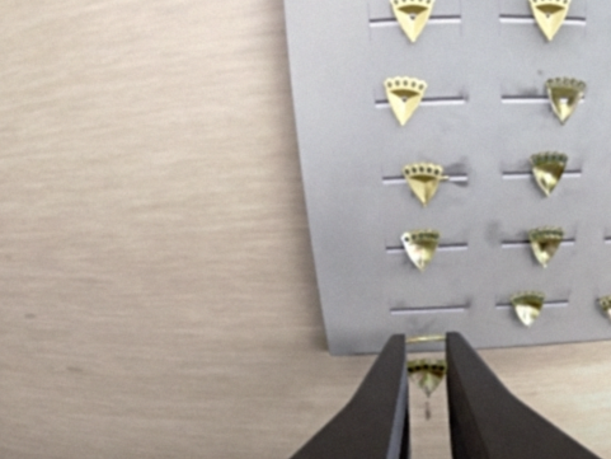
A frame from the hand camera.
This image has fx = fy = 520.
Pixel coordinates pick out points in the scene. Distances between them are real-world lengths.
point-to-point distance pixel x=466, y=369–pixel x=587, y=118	2.6 in.
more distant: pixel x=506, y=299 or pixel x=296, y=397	Pixel x=296, y=397.
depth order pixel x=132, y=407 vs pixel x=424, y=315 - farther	Pixel x=132, y=407.
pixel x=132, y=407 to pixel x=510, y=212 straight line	6.1 in.
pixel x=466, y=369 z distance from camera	3.3 in.
